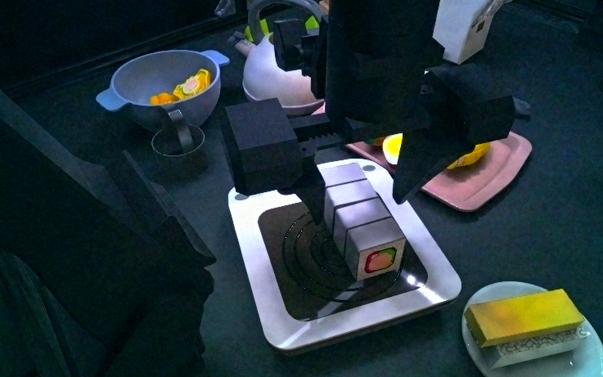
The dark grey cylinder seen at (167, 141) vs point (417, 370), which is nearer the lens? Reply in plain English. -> Looks like point (417, 370).
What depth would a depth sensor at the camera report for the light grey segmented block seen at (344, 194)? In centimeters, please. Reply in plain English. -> 34.3 centimetres or so.
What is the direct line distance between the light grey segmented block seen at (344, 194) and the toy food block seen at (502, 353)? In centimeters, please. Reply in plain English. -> My estimate is 15.5 centimetres.
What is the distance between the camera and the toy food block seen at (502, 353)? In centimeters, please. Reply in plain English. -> Approximately 29.3 centimetres.
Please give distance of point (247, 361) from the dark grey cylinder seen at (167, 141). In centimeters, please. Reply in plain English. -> They're about 25.9 centimetres apart.
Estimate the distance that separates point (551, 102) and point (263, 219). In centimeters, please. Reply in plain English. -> That's roughly 42.2 centimetres.
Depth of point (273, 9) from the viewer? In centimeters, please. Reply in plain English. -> I'd say 75.0 centimetres.
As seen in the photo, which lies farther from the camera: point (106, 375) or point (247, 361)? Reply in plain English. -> Point (247, 361), it's more distant.
